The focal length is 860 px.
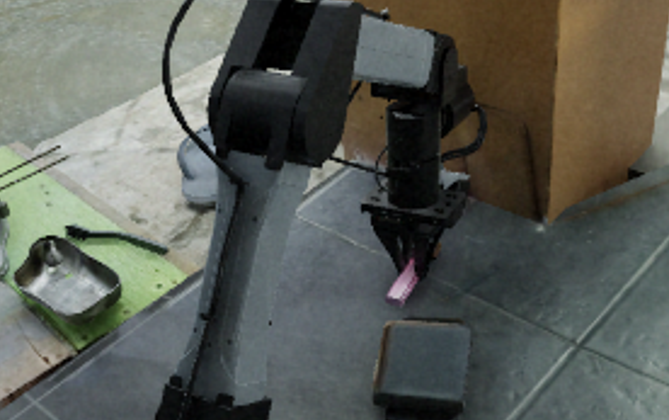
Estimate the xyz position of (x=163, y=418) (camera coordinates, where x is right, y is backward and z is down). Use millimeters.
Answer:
(-138, -680, 167)

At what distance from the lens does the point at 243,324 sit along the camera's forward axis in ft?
2.18

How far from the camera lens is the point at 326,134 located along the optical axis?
66.8cm

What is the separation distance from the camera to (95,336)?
98.6 centimetres

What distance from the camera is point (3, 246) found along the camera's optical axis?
3.804 ft

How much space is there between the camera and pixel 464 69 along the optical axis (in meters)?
0.97

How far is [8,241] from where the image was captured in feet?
3.87

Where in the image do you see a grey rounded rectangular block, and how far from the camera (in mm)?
[420,377], 845 mm

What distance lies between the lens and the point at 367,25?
73.0cm

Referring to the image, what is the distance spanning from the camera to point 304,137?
0.64 meters

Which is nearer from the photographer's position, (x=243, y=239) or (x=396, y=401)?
(x=243, y=239)

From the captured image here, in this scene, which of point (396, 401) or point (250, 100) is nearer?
point (250, 100)

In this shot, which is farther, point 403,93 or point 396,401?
point 403,93

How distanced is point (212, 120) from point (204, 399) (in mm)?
218

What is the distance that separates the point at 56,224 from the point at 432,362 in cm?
60.8

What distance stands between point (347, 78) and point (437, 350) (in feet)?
1.06

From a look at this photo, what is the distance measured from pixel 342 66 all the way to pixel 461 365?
34.2 cm

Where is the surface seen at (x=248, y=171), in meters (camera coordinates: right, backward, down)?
(-0.067, -0.662, -0.030)
